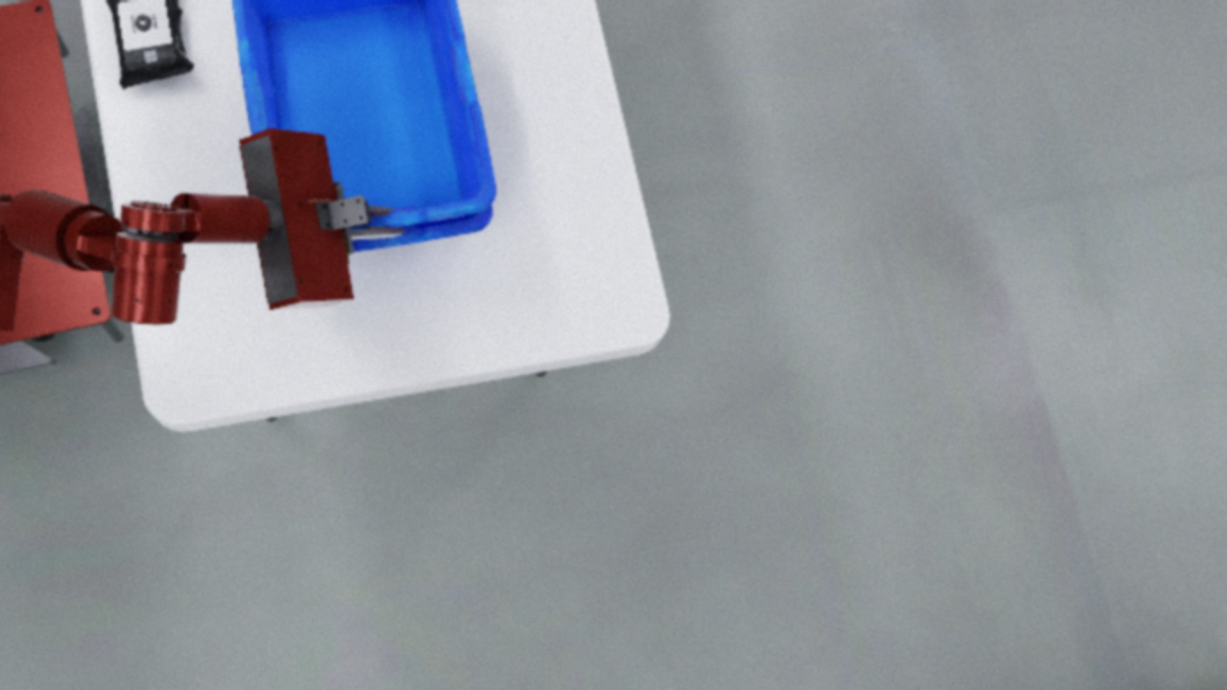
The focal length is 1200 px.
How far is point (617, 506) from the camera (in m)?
2.106
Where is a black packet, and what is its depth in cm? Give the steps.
Location: (150, 29)
Opposite edges: (116, 44), (180, 33)
Size in the image = √((180 - 116)² + (44 - 33)²) = 65 px
Physical size ≈ 7.2 cm
Distance from the camera = focal length × physical size / size in the image = 1200 × 7.2 / 65 = 132.9 cm
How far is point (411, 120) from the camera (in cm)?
135.2
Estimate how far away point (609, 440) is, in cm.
213.4
